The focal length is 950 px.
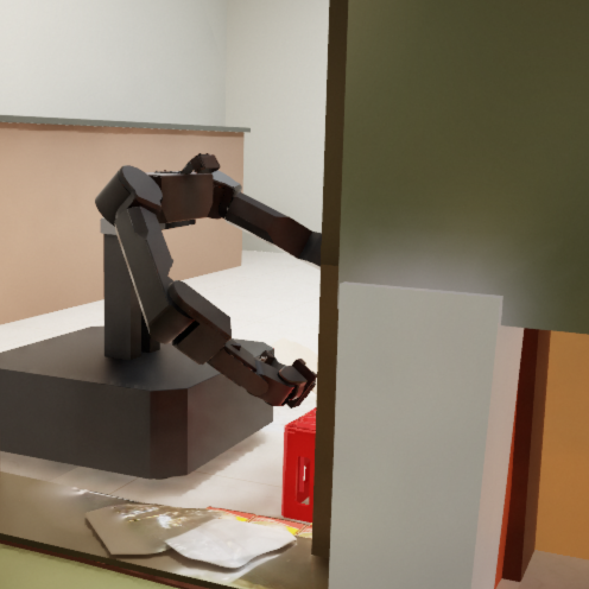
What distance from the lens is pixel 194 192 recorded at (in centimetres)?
240.9

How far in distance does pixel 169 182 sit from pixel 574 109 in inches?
49.46

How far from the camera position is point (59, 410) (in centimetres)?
225.6

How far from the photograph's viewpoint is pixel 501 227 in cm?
128.2

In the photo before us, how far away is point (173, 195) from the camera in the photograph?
91.29 inches

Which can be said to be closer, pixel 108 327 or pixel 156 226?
pixel 156 226

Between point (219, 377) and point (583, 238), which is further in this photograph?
point (219, 377)

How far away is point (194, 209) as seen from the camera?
2.42 metres

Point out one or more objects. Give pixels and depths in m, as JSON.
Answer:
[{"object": "shiny plastic bag", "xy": [121, 536], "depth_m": 1.689}, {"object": "white bag", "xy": [241, 536], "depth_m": 1.693}]

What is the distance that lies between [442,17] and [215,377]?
1.24 meters

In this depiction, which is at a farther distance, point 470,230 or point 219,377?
point 219,377

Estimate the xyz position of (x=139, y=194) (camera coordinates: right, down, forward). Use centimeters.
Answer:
(-35.0, -22.6, 214.9)

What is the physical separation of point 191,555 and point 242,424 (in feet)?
2.85

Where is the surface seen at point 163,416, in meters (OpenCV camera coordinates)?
(-0.299, 0.277, 2.168)

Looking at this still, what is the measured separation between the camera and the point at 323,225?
5.135ft

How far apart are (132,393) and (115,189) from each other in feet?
1.53

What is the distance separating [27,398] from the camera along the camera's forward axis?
2.29 m

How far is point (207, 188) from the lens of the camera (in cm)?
247.0
